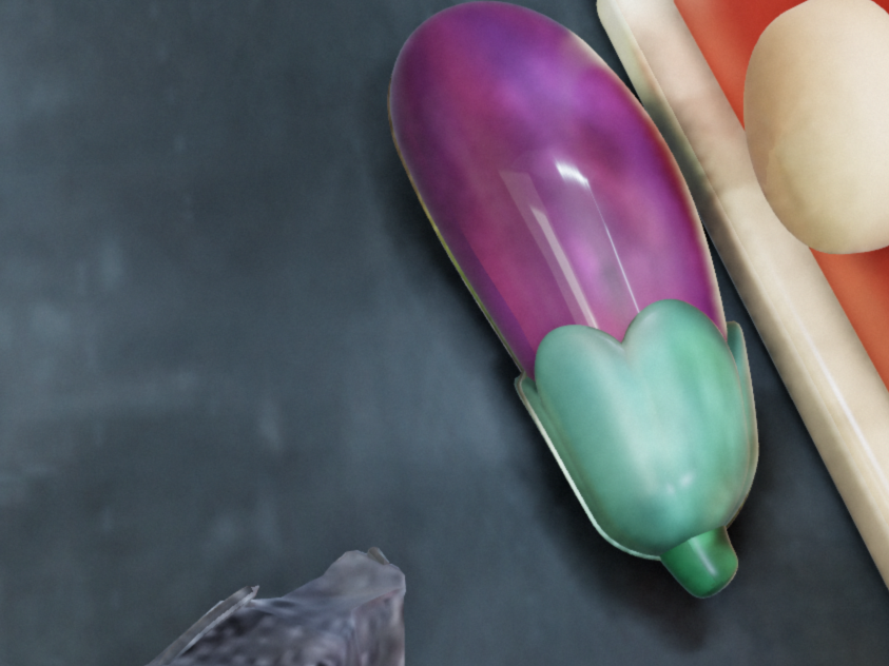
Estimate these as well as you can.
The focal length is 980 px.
The true width of the purple eggplant is 2.9 cm.
The longest side of the purple eggplant is approximately 7.6 cm.
